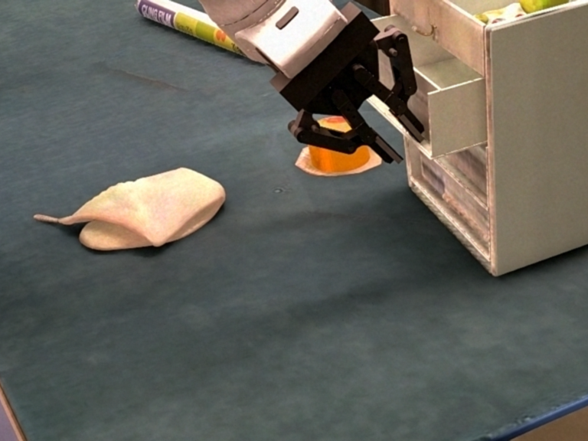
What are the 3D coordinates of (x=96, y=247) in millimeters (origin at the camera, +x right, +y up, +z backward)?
(-204, -28, -1283)

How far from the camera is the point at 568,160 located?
1135 mm

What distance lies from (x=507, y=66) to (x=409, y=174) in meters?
0.280

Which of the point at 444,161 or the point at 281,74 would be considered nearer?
the point at 281,74

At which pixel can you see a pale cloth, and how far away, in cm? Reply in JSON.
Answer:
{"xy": [155, 223], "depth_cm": 128.0}

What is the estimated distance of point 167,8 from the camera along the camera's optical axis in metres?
1.821

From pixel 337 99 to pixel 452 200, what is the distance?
248 mm

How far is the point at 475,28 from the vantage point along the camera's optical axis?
1.056 m

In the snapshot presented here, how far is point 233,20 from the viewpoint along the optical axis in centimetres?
97.6

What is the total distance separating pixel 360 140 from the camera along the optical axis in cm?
109.2

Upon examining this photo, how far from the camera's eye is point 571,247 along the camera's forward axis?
1184 millimetres

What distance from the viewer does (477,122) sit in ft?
3.574

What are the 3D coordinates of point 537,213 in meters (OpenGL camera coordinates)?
(0.227, 0.006, -1.148)

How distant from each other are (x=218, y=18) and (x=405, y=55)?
0.175 metres

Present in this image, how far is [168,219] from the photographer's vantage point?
1.289 metres

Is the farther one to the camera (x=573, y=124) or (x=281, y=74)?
(x=573, y=124)

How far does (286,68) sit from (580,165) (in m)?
0.341

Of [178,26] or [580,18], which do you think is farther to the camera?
[178,26]
